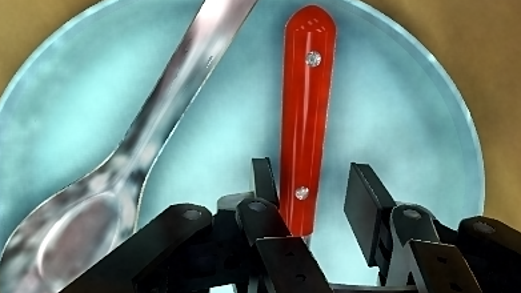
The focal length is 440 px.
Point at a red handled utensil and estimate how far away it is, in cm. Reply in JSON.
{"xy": [304, 63], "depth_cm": 14.7}
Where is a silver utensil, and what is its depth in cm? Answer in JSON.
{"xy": [28, 283], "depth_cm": 17.4}
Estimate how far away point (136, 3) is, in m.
0.140
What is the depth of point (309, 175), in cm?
16.2
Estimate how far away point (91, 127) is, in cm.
16.7
